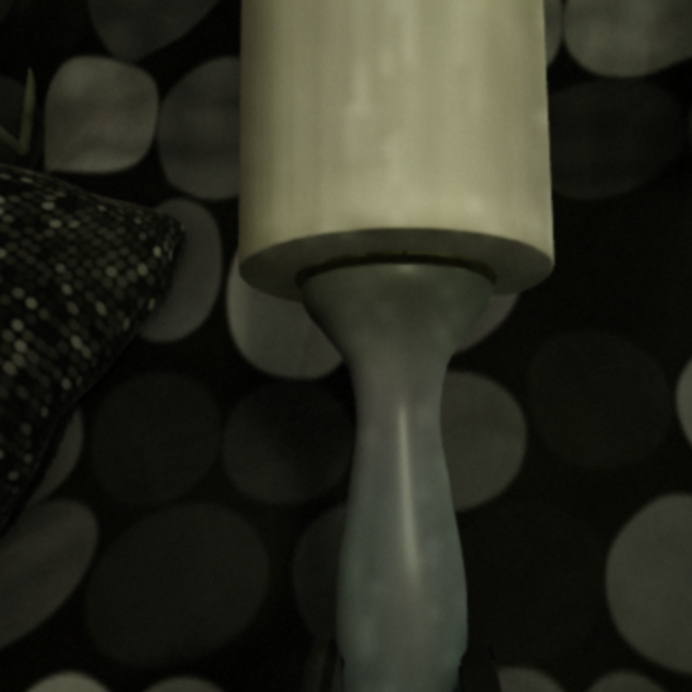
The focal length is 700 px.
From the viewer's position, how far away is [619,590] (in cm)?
30.4

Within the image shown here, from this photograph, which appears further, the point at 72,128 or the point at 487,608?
the point at 72,128

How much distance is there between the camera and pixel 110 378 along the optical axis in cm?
36.1

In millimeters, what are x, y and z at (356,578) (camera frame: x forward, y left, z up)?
(125, -2, -42)

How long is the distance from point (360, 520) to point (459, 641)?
0.03m

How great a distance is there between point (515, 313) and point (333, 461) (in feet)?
0.38

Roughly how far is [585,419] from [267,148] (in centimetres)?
25.1

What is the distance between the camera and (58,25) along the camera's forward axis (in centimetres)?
43.6

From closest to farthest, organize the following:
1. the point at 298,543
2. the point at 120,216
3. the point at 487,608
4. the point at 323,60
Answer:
1. the point at 323,60
2. the point at 487,608
3. the point at 298,543
4. the point at 120,216

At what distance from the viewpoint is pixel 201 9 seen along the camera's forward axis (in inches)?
16.40

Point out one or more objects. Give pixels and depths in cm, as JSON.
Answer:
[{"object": "lint roller", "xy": [340, 121], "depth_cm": 11.5}]

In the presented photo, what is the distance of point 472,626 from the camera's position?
0.990 feet

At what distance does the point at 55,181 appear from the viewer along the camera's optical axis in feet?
1.16

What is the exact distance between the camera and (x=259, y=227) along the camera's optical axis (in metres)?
0.12

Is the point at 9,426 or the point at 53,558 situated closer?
the point at 9,426

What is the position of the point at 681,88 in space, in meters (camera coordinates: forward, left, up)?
(0.373, -0.180, 0.138)

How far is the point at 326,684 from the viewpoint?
11.7 cm

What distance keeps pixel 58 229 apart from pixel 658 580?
321 mm
